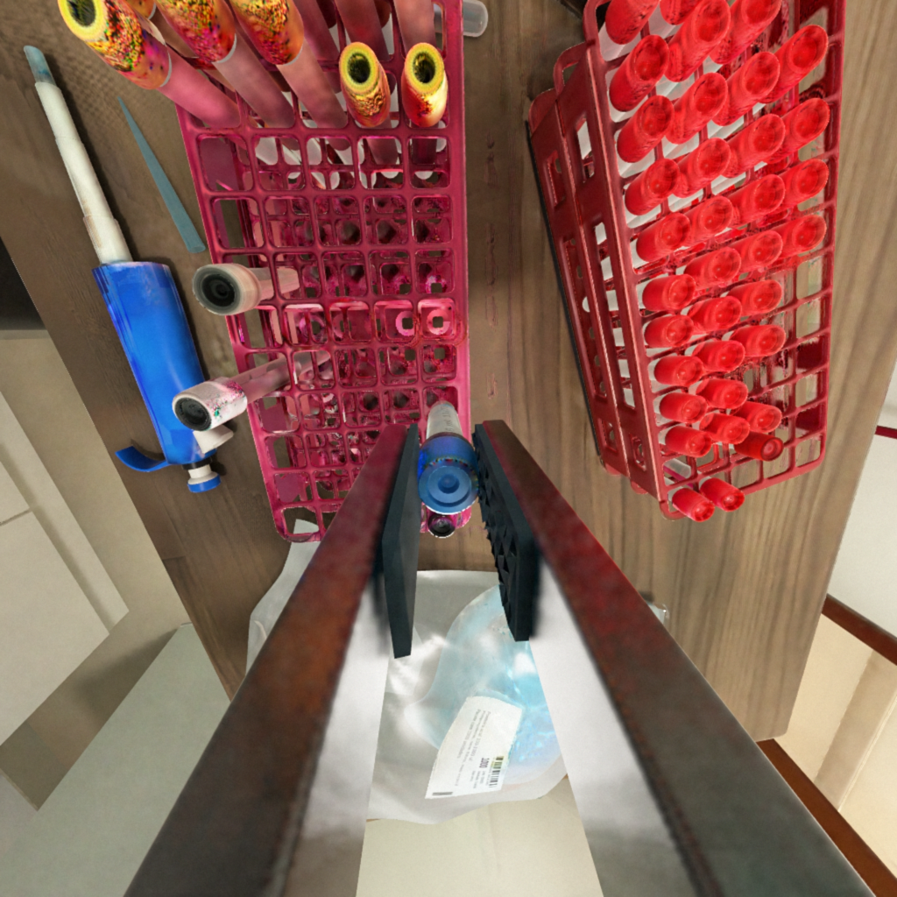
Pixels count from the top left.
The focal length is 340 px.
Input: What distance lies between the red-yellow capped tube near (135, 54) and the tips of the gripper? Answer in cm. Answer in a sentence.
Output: The distance from the fingertips to the red-yellow capped tube near (135, 54) is 14.3 cm.
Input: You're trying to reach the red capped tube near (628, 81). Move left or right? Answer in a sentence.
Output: Measured against the claw, the red capped tube near (628, 81) lies right.
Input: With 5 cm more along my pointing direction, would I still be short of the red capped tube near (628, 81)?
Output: yes
